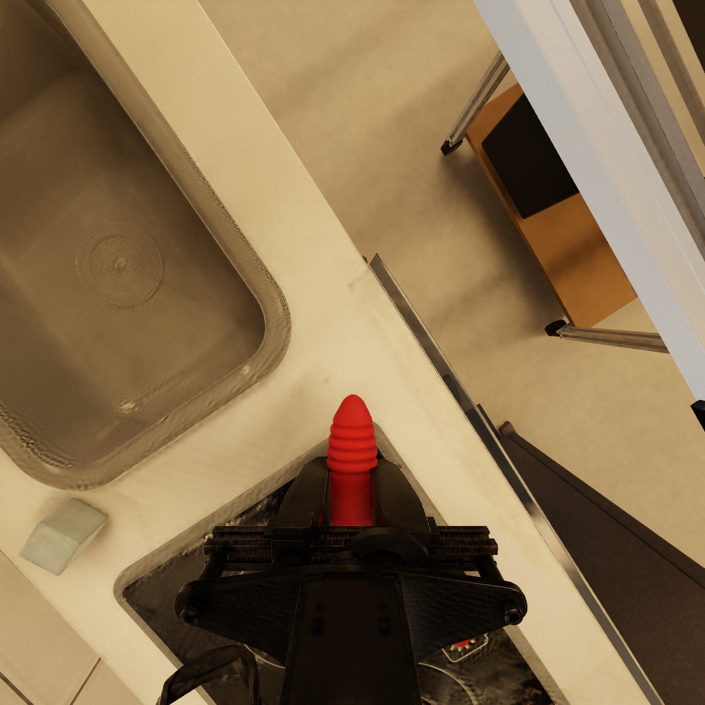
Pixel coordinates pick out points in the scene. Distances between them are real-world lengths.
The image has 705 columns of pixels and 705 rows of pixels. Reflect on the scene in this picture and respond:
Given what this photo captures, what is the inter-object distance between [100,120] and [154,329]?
148 millimetres

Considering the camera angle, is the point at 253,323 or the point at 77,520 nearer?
the point at 77,520

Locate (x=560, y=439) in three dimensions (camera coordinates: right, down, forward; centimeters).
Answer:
(48.7, 20.4, 76.7)

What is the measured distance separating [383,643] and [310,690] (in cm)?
1.8

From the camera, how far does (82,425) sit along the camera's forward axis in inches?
8.73

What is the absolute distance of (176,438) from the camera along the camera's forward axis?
7.48 inches

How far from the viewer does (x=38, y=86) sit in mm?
210

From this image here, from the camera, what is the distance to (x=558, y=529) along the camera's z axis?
49.9 centimetres

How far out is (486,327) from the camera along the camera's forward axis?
0.726m

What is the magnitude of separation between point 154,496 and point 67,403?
0.307ft

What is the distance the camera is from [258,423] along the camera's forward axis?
19.3 centimetres

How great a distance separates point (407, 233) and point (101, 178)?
22.19 inches

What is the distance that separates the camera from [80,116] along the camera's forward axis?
0.227m

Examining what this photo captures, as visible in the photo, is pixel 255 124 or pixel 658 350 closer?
pixel 255 124

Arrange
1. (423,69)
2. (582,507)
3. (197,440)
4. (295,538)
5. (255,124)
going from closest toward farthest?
(295,538), (255,124), (197,440), (582,507), (423,69)

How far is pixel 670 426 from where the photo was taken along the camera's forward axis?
30.36 inches

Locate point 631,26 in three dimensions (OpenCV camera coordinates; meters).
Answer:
(0.121, -0.141, 0.141)
